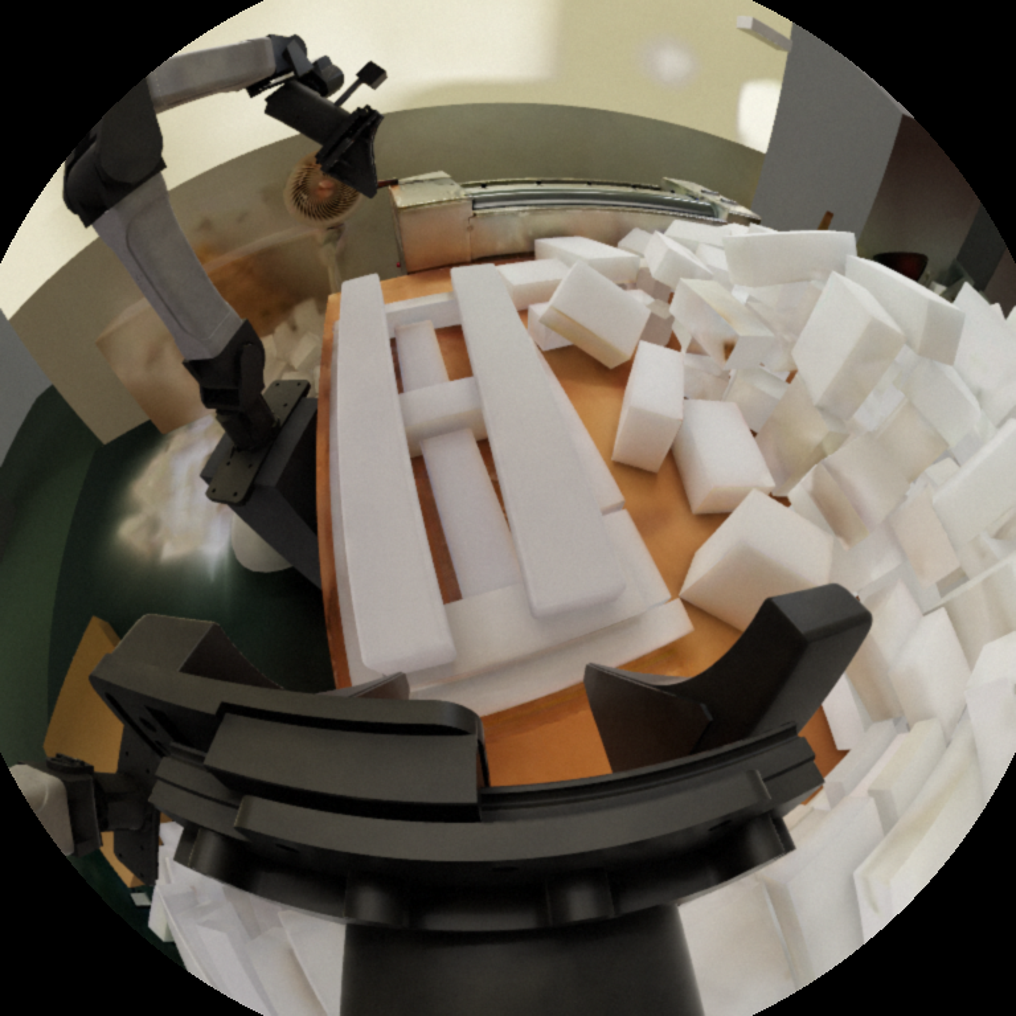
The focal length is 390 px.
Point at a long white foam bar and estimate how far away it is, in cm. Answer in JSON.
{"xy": [566, 558], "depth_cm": 25.1}
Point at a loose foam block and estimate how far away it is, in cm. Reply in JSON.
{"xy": [839, 492], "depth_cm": 21.7}
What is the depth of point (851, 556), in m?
0.233
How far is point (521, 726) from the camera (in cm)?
26.4
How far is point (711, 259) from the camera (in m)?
0.449
